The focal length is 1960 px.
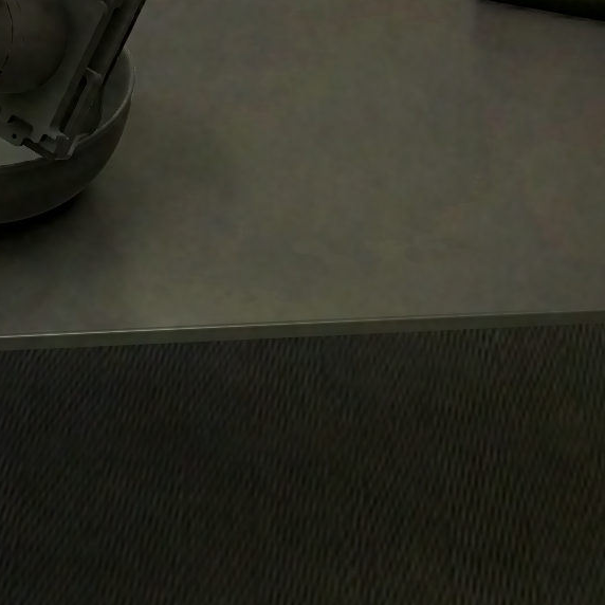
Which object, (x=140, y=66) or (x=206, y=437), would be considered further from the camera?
(x=206, y=437)

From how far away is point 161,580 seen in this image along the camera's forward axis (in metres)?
1.876

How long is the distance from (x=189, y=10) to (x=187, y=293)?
0.300 m

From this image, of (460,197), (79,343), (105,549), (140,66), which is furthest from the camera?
(105,549)

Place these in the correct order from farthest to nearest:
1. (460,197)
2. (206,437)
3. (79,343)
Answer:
(206,437) → (460,197) → (79,343)

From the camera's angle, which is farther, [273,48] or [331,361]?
[331,361]

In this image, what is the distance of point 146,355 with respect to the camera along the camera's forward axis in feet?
7.008

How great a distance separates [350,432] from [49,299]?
3.366ft

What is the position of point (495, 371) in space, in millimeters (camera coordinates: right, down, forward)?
(208, 75, 2113)

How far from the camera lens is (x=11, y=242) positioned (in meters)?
1.079

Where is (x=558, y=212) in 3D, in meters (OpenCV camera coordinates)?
(0.144, -0.051, 1.099)

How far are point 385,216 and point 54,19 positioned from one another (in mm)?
246

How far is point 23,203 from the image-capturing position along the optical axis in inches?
41.32

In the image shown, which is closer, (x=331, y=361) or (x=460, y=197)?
(x=460, y=197)

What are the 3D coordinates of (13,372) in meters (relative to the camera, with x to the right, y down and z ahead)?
(-0.312, 0.076, 2.115)

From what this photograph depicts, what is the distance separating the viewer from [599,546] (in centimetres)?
190.9

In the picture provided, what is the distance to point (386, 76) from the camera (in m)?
1.212

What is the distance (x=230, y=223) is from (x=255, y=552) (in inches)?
33.90

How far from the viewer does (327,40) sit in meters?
1.246

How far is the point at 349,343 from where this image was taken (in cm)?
215.2

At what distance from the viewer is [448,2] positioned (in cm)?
128.3

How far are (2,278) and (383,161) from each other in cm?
23.6

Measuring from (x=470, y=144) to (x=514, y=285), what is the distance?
0.135m
